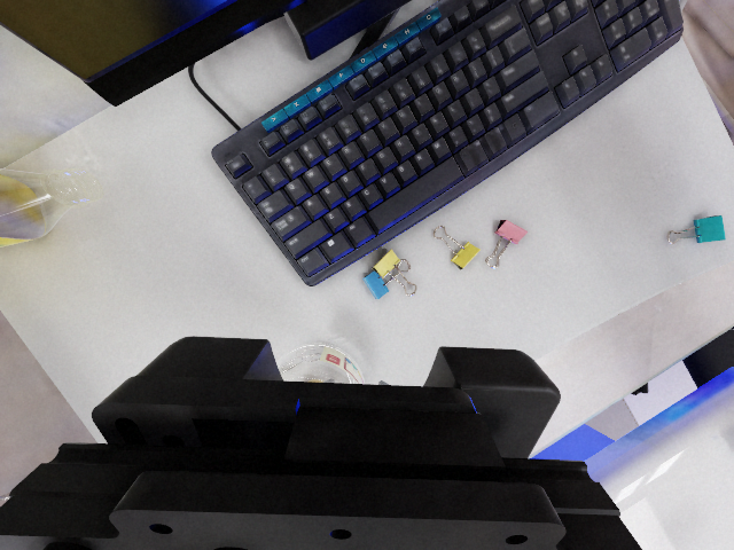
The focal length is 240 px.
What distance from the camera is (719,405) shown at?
335mm

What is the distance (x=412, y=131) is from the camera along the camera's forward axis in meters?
0.209

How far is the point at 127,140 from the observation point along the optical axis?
0.225m

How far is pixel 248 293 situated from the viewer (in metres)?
0.237

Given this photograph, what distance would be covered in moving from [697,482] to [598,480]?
0.413 ft

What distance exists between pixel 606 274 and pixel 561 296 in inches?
2.15

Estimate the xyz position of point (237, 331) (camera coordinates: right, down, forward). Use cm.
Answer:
(-13.0, 5.7, 23.8)

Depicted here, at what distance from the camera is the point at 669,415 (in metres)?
0.353

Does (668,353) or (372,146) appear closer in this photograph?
(372,146)

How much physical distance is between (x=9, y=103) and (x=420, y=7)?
37.2 centimetres

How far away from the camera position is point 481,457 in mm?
32

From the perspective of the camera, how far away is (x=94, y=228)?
8.94 inches

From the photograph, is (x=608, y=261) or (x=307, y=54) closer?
(x=307, y=54)

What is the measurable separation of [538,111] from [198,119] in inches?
12.58

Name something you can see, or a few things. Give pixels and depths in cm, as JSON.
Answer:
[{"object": "blue clip", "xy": [376, 291], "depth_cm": 23.3}, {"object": "black keyboard", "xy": [420, 116], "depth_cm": 20.9}, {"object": "teal clip", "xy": [715, 232], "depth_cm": 24.6}, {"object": "yellow clip", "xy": [383, 265], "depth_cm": 23.0}, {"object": "pink clip", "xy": [506, 227], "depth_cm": 23.9}]

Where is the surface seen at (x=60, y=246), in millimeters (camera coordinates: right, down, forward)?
(-293, -27, 226)

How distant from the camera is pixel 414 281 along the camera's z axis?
0.245m

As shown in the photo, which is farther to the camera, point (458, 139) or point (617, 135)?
point (617, 135)
